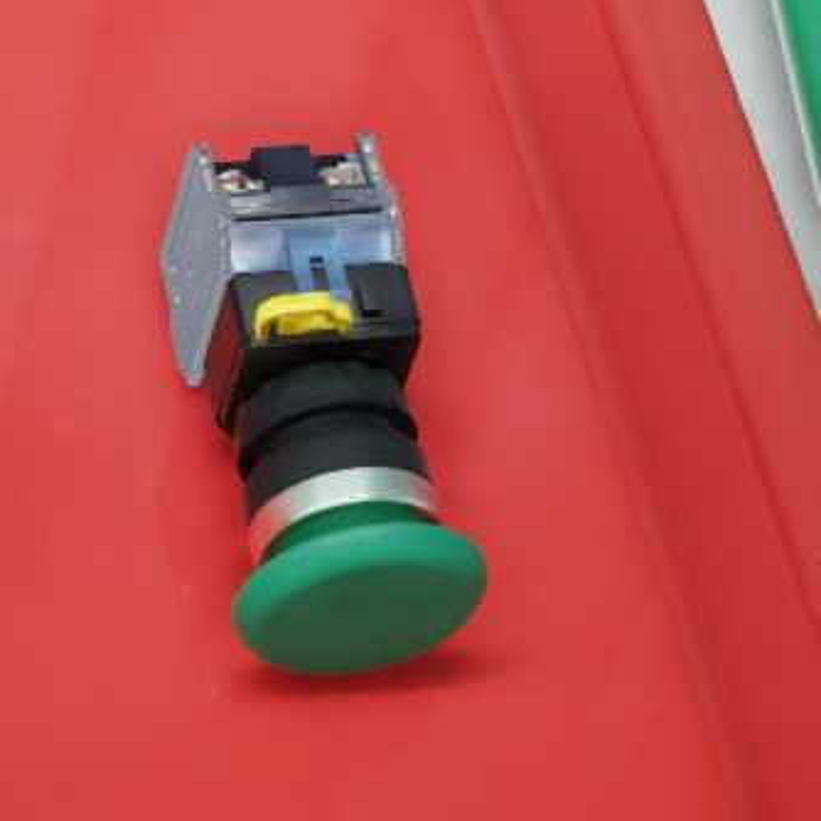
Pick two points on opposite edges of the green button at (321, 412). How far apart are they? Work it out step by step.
Physical size ~ 7.9 cm
Opposite edges: (265, 147), (376, 670)
Size in pixels = sqrt((376 - 265)**2 + (670 - 147)**2) = 535 px
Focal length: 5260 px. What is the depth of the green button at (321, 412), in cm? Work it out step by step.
Distance from the camera = focal length * physical size / size in pixels = 5260 * 7.9 / 535 = 77.7 cm
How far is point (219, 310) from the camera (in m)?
0.77
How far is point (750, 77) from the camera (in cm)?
84.6
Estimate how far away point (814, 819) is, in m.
0.75
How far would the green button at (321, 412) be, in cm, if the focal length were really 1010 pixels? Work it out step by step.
Distance from the camera = focal length * physical size / size in pixels = 1010 * 7.9 / 535 = 14.9 cm
